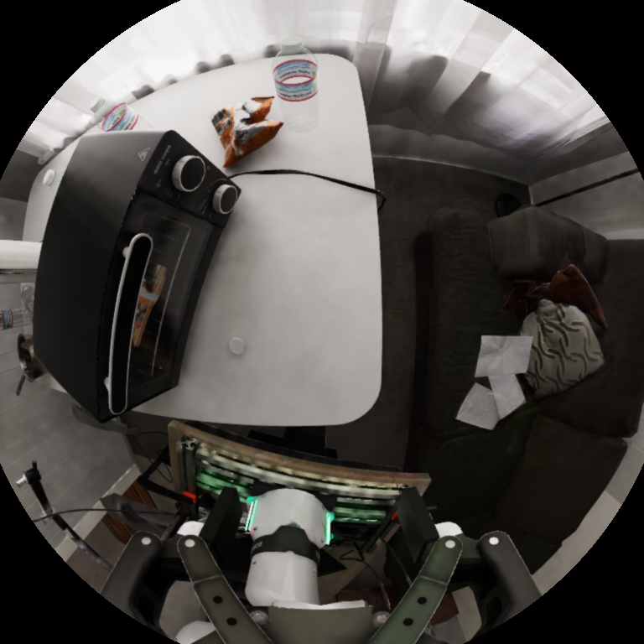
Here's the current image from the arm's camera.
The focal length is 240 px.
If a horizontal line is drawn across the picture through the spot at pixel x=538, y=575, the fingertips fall above it.
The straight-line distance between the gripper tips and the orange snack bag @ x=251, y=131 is 44.6 cm.
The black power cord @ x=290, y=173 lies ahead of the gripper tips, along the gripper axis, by 21.1 cm.
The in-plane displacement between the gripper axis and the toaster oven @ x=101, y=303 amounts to 22.4 cm left and 10.9 cm up.
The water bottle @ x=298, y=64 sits 41.1 cm from the gripper's fingertips.
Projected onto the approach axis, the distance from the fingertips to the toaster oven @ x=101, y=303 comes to 6.9 cm.
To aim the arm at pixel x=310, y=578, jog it 1.6 cm left and 29.0 cm down.
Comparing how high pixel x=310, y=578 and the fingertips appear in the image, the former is lower.
